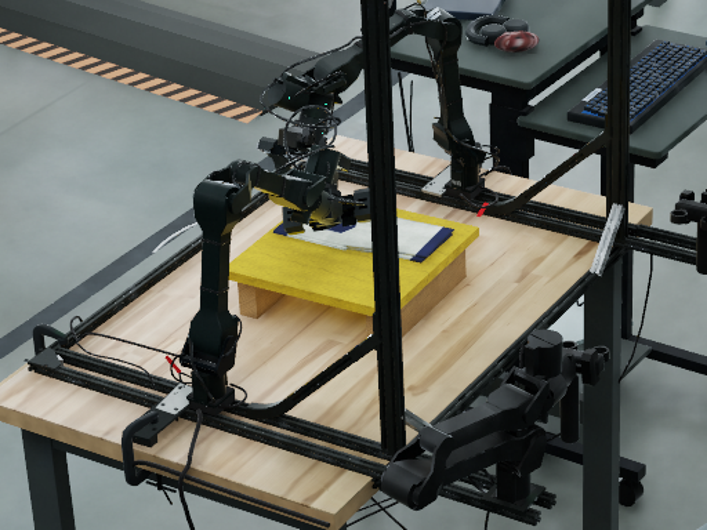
Find which of point (680, 402) and point (263, 428) lies farther from the camera.
a) point (263, 428)
b) point (680, 402)
Answer: b) point (680, 402)
What's the depth to the yellow wooden platform near (293, 268)?
a) 4.41 meters
b) 9.11 meters
Answer: a) 4.41 meters
Estimate, in the real 3D scene, the distance from the yellow wooden platform near (293, 268) to point (680, 402).
a) 1.66 meters
b) 2.43 meters
Answer: a) 1.66 meters
